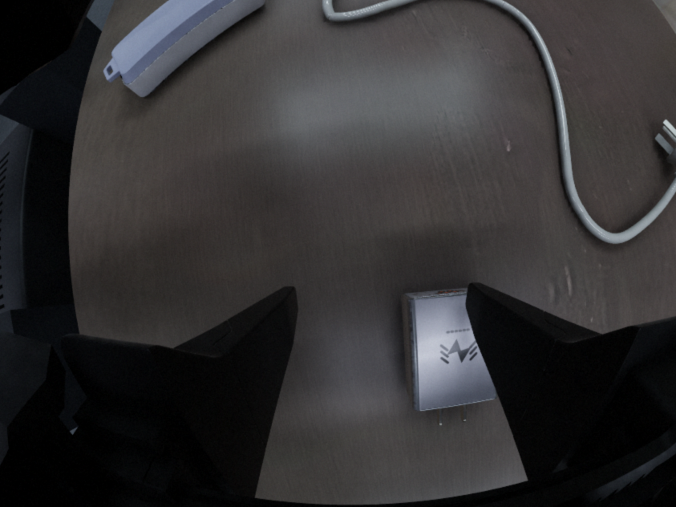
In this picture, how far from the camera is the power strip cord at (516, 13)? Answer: That's 148mm.
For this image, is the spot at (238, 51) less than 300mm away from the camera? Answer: Yep.
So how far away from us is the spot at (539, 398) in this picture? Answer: The camera is 59mm from the spot at (539, 398).
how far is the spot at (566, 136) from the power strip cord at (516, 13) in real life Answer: roughly 108mm
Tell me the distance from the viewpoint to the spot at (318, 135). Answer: About 157mm.
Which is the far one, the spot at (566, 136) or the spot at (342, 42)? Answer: The spot at (342, 42) is deeper.
